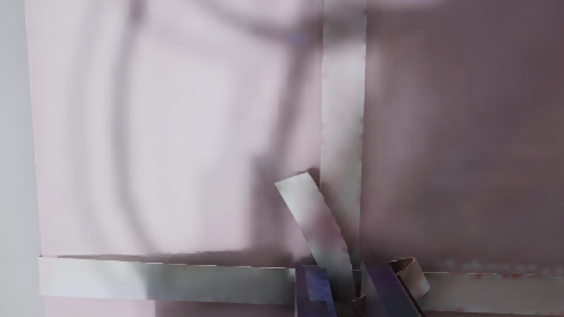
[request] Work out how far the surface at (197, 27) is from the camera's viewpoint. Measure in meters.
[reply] 0.096 m.
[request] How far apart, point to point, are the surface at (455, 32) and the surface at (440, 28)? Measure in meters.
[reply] 0.004 m.
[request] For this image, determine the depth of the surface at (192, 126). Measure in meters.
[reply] 0.099 m.
